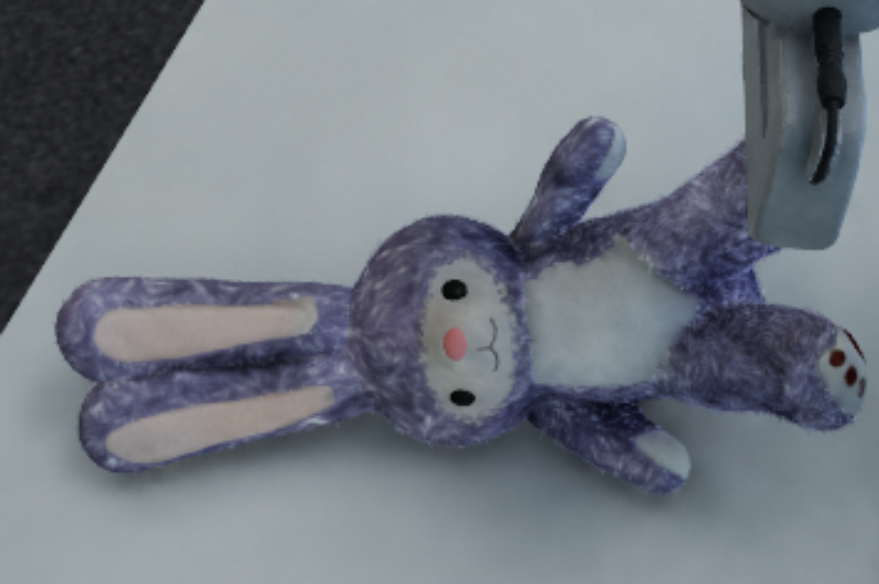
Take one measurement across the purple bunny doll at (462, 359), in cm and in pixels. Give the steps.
Real span ≈ 35.5 cm
Edge pixels: (118, 472), (764, 261)
Apparent span = √((764 - 118)² + (472 - 261)²) = 680 px
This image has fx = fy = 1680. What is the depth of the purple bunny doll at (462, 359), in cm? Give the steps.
Depth = focal length × real span / apparent span = 1680 × 35.5 / 680 = 87.7 cm
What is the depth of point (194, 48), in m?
1.107
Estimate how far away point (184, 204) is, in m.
1.023
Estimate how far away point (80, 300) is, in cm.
88.0
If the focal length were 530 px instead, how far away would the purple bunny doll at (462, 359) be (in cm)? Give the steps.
Depth = focal length × real span / apparent span = 530 × 35.5 / 680 = 27.7 cm
